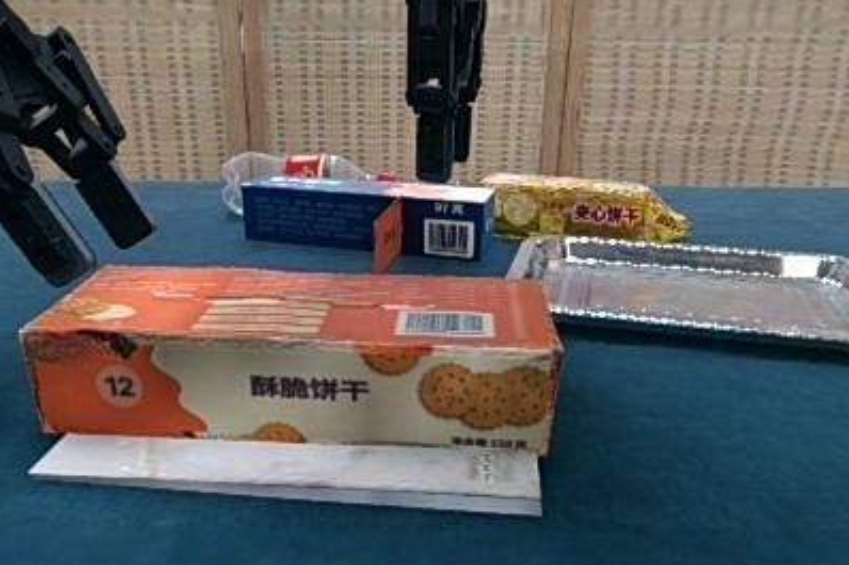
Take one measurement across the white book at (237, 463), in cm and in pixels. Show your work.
Actual size: about 20.5 cm
Edges: (51, 451), (539, 484)
Size in the image = sqrt((539 - 51)^2 + (484 - 451)^2) = 489 px
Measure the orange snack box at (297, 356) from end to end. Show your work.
Actual size: about 22.4 cm
Edges: (21, 344), (560, 368)
Size in the image = sqrt((560 - 21)^2 + (368 - 344)^2) = 540 px
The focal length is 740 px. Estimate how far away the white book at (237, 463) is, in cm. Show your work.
Depth = focal length * actual size / size in the image = 740 * 20.5 / 489 = 31.0 cm
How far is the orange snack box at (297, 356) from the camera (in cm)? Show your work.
Depth = focal length * actual size / size in the image = 740 * 22.4 / 540 = 30.7 cm
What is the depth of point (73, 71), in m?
0.36
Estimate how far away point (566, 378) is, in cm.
39.8
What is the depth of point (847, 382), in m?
0.40
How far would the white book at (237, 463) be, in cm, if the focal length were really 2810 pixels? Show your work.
Depth = focal length * actual size / size in the image = 2810 * 20.5 / 489 = 117.8 cm
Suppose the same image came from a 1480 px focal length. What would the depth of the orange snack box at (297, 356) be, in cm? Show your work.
Depth = focal length * actual size / size in the image = 1480 * 22.4 / 540 = 61.4 cm
